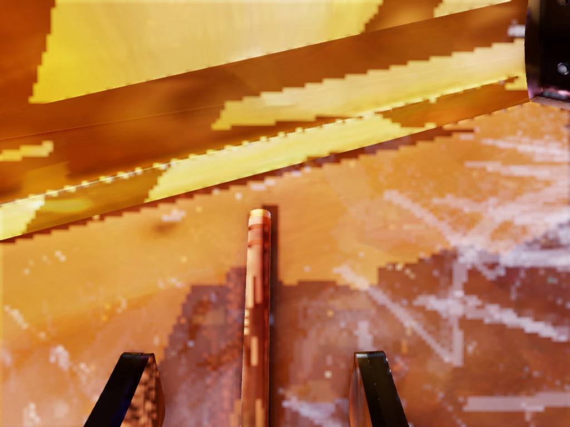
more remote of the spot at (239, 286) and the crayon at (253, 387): spot at (239, 286)
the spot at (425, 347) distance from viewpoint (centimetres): 11.7
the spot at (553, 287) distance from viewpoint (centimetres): 12.5
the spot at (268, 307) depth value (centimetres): 11.6
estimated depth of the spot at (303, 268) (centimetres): 12.8
